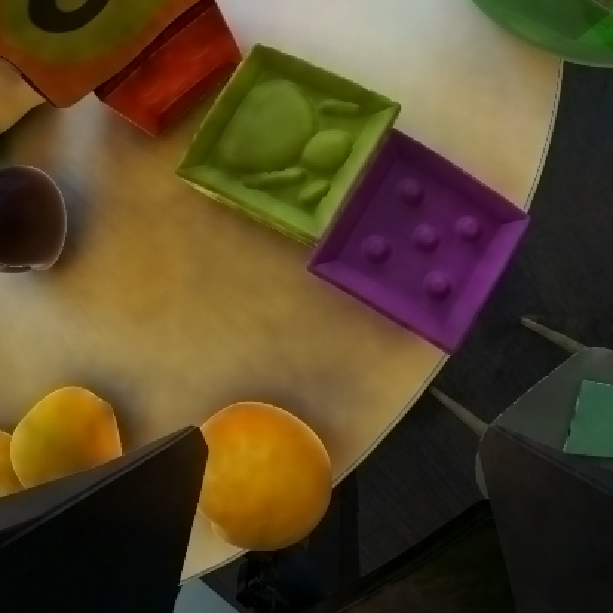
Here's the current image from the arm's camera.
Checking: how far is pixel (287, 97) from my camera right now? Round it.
Roughly 5 inches from the viewpoint.
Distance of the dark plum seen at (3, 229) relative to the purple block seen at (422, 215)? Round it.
I get 6 inches.
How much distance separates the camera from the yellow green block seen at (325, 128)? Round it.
The yellow green block seen at (325, 128) sits about 5 inches away.
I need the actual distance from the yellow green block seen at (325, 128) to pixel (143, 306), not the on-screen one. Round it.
About 5 inches.
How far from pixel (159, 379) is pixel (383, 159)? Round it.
My estimate is 6 inches.
